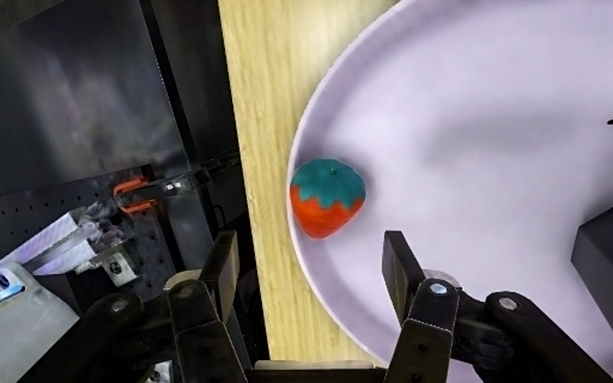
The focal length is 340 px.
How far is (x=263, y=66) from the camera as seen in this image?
0.220 m

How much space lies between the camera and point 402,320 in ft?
0.396

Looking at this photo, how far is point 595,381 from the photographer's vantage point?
0.248 ft

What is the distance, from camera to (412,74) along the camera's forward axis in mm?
190

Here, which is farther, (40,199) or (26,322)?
(40,199)

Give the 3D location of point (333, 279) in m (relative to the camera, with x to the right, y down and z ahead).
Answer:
(0.019, 0.062, 0.240)

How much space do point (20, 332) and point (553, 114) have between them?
41.7 cm

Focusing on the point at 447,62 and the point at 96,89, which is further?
the point at 96,89

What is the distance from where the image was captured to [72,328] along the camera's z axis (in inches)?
3.59

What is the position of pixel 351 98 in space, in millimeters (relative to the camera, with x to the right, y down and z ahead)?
(27, -56, 205)

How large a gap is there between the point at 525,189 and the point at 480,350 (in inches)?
4.72

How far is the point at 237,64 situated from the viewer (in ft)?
0.738

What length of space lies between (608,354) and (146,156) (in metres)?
0.368

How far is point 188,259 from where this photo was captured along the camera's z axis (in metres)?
0.335

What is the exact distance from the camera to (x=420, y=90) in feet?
0.626

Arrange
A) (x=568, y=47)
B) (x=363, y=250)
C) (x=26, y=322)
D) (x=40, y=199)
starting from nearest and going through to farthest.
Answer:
(x=568, y=47)
(x=363, y=250)
(x=26, y=322)
(x=40, y=199)

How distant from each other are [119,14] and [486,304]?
330 millimetres
